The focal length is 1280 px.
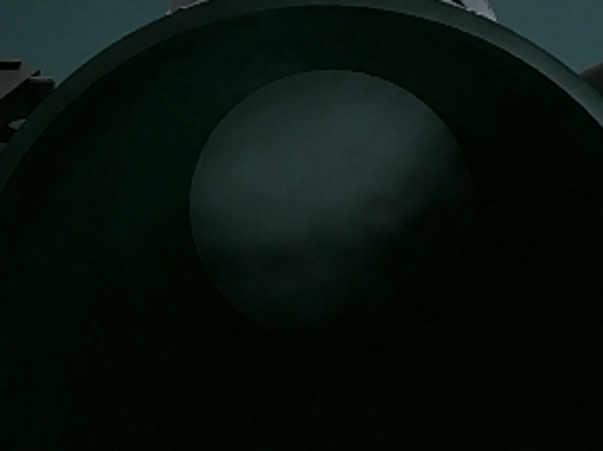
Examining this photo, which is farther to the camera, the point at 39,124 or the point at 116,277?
the point at 116,277

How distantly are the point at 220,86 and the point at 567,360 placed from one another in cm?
6.1

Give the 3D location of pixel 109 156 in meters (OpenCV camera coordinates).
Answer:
(-0.025, -0.009, 0.173)

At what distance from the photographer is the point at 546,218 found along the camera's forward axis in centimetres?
17.7

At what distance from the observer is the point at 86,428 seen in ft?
0.520

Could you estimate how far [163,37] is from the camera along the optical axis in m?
0.122

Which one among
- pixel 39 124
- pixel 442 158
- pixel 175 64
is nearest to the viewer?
pixel 39 124

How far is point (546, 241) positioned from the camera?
178 millimetres

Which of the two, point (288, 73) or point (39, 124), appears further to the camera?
point (288, 73)

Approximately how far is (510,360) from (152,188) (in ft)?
0.186

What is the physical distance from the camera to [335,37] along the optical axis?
0.176 metres

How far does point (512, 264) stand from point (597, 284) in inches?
1.01

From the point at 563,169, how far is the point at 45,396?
0.072 meters

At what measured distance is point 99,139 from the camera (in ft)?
0.534

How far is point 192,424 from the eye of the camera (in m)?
0.181

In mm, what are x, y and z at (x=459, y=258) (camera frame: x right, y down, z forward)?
(24, 5, 194)

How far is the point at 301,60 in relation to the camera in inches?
7.22
